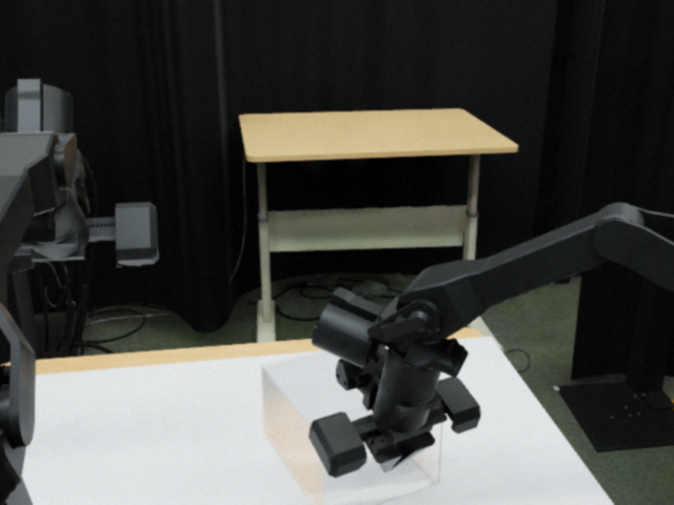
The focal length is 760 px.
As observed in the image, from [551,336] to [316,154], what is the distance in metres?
1.117

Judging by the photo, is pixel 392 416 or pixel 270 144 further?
pixel 270 144

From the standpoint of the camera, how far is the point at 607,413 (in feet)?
7.396

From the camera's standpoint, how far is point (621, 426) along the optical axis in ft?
7.200

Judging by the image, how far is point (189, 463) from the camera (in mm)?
971

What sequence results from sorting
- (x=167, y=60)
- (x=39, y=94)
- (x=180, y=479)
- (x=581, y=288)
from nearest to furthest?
(x=39, y=94)
(x=180, y=479)
(x=581, y=288)
(x=167, y=60)

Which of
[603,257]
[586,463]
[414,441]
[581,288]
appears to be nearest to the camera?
[603,257]

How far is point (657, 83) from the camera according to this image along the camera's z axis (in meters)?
2.100

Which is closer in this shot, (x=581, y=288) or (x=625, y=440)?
(x=625, y=440)

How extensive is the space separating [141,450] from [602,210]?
66.5 cm

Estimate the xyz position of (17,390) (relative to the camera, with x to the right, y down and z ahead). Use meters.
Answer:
(-0.173, 0.075, 0.420)

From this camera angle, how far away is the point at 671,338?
2.287m

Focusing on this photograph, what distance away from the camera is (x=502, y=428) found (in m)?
1.035

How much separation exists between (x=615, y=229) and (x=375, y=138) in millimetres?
1884

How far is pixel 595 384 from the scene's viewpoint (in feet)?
7.895

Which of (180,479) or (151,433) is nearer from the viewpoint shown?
(180,479)

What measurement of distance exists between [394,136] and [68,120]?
1.854 m

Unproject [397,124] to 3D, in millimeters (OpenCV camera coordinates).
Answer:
(211, -445, 2642)

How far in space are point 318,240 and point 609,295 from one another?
0.988 m

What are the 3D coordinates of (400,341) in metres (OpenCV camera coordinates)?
(0.063, 0.087, 0.745)

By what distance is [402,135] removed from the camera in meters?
2.498

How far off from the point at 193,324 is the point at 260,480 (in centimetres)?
186.0

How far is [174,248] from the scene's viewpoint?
2.738m
